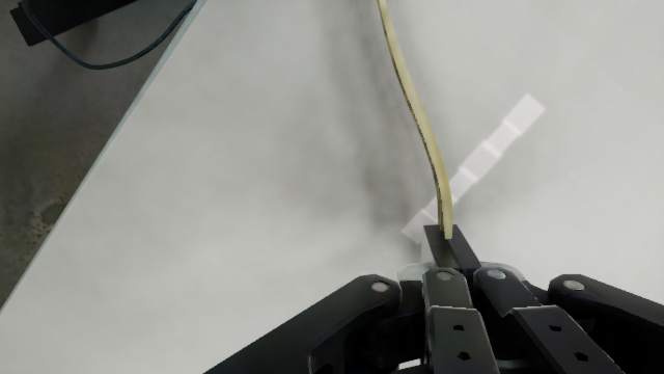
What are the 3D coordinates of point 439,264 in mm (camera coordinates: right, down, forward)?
(32, 23, 134)

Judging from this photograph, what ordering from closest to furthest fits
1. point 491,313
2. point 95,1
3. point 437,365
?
1. point 437,365
2. point 491,313
3. point 95,1

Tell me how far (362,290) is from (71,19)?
97.0cm

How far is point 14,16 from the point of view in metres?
0.86

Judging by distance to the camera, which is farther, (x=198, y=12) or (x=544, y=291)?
(x=198, y=12)

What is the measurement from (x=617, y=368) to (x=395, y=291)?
0.164ft

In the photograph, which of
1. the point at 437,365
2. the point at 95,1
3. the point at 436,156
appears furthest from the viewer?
the point at 95,1

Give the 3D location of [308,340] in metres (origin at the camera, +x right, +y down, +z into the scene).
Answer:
(-0.005, 0.034, 0.098)

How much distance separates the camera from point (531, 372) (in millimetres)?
91

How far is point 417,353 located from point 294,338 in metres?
0.04

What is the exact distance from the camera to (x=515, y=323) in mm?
98

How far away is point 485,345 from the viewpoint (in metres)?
0.09

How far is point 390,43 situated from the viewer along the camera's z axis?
139 mm

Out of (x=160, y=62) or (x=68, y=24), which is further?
(x=68, y=24)

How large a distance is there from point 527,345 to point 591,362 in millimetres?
13

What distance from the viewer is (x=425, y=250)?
0.521 feet

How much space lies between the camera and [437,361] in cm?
8.5

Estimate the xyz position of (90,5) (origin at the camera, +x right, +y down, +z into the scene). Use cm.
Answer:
(-46.1, -34.6, 85.4)

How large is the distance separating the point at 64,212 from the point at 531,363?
0.18 m

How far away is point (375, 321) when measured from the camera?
4.54 inches

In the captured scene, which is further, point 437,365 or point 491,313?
point 491,313

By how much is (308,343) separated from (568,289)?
68mm

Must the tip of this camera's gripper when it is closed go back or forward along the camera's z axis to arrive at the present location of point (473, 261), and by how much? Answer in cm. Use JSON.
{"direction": "back", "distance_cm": 3.3}

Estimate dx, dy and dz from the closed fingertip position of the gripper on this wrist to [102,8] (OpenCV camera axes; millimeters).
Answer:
(-480, -364, 686)

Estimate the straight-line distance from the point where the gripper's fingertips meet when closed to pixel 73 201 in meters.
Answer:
0.15

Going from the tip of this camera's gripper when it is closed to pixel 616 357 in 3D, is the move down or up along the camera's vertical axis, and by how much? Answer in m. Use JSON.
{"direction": "down", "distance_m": 0.020}

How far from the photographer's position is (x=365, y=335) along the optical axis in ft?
0.41
